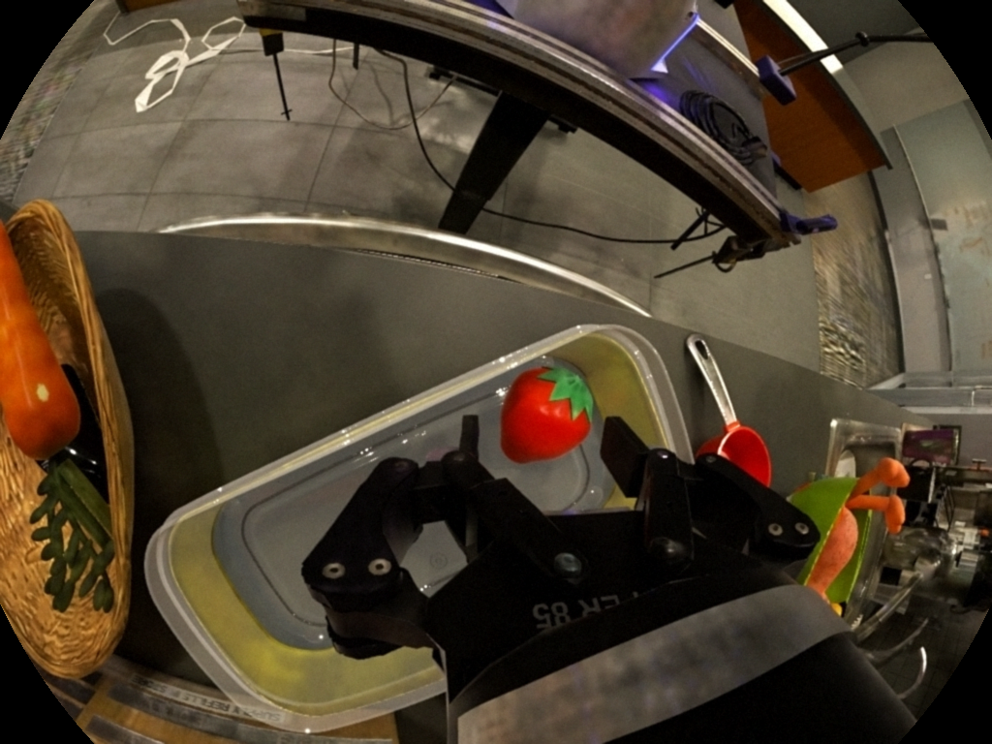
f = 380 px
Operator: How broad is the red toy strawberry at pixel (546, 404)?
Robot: 0.042 meters
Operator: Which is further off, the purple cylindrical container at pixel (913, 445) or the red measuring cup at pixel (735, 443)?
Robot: the purple cylindrical container
